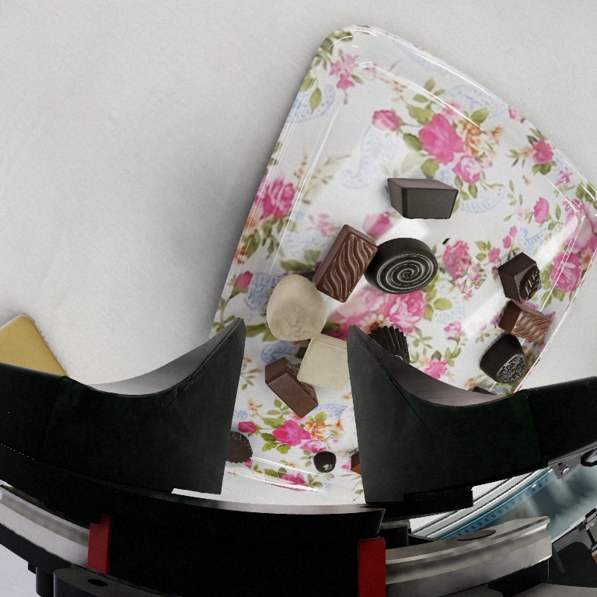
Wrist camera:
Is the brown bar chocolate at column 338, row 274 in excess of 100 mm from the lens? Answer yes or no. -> Yes
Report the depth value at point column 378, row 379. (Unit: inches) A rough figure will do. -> Roughly 4 in.
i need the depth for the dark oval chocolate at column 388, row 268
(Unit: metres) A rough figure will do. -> It's 0.14 m away.
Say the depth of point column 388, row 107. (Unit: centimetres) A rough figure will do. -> Point column 388, row 107 sits about 13 cm away.
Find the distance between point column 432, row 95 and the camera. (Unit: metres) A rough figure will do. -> Its depth is about 0.12 m.
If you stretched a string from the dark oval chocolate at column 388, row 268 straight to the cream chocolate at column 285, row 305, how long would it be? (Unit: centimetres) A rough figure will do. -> roughly 5 cm
